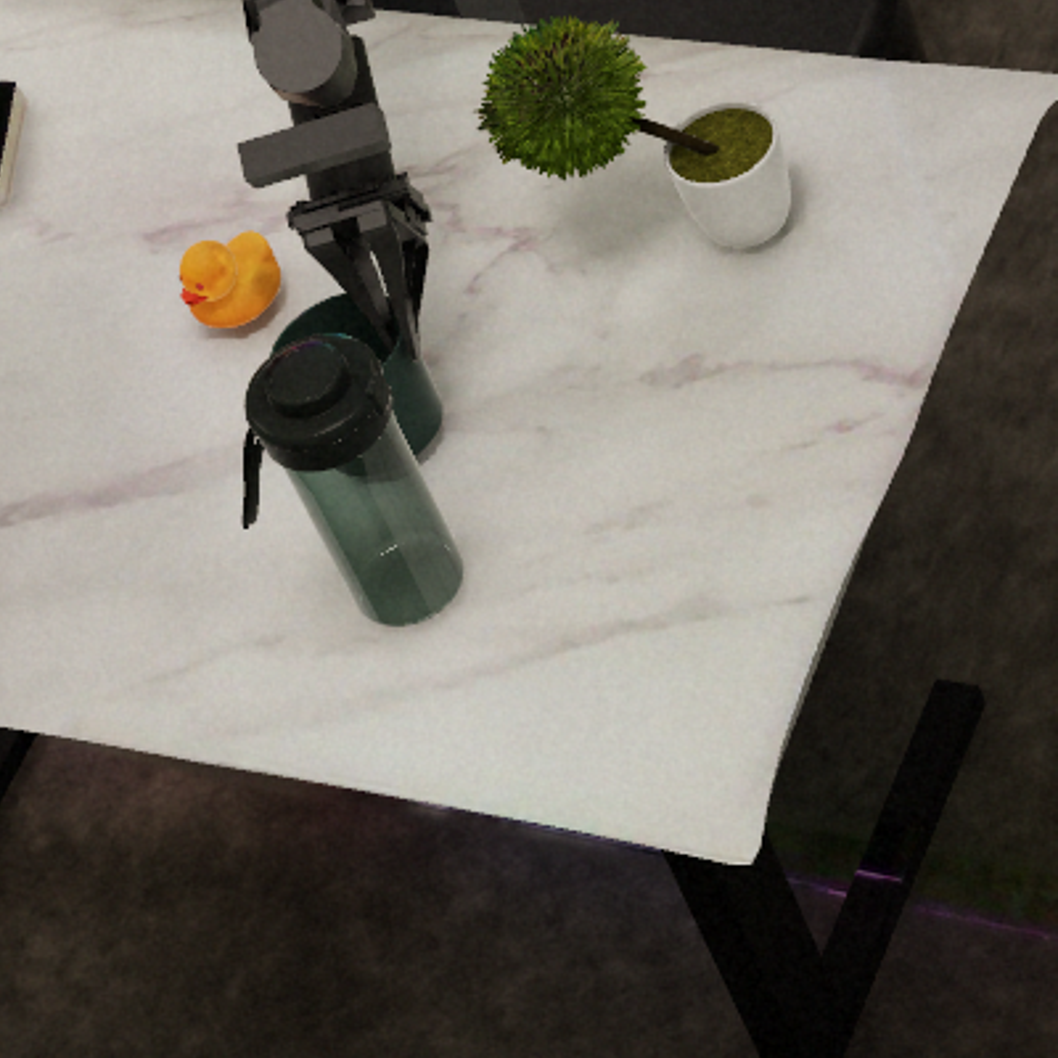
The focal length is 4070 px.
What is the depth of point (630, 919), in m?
3.279
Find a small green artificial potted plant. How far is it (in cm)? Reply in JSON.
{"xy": [718, 175], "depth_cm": 262.8}
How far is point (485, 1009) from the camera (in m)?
3.272
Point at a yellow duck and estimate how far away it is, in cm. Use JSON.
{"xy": [226, 271], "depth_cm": 275.3}
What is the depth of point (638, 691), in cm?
247.5
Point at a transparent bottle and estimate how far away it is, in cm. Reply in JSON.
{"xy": [390, 540], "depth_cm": 250.6}
